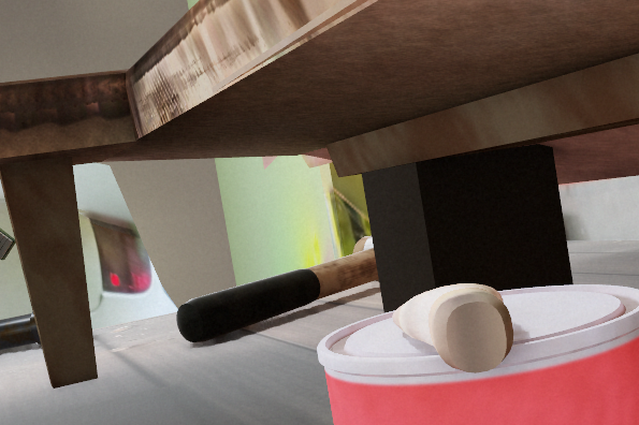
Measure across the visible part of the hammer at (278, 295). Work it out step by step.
Physical span ≈ 3.1 cm
Edges: (272, 277), (285, 312)
Span in pixels = √((285 - 272)² + (312 - 277)²) = 37 px
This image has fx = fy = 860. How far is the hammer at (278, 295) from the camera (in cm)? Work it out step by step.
Distance from the camera = focal length · physical span / span in pixels = 860 · 3.1 / 37 = 72.1 cm
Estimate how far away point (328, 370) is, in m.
0.189
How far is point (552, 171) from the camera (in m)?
0.556
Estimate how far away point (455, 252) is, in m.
0.523
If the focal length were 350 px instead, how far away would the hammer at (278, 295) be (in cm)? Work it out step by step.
Distance from the camera = focal length · physical span / span in pixels = 350 · 3.1 / 37 = 29.3 cm
